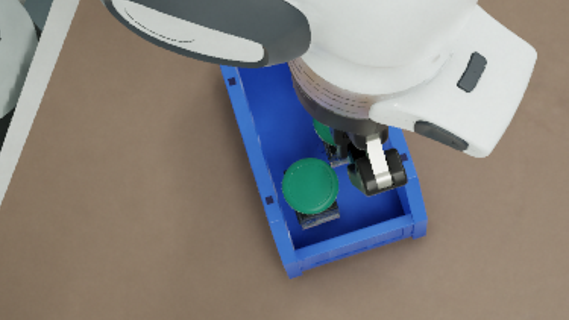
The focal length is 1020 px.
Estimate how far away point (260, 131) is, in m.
0.800
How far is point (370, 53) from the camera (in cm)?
43.8
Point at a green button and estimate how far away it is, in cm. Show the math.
Pixel: (317, 188)
Endpoints: (285, 200), (338, 181)
Span in pixels = √((338 − 285)² + (200 − 181)²) = 56 px
Actual span ≈ 3.9 cm
Depth = focal length × actual span / span in pixels = 1020 × 3.9 / 56 = 71.0 cm
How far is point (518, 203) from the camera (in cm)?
78.8
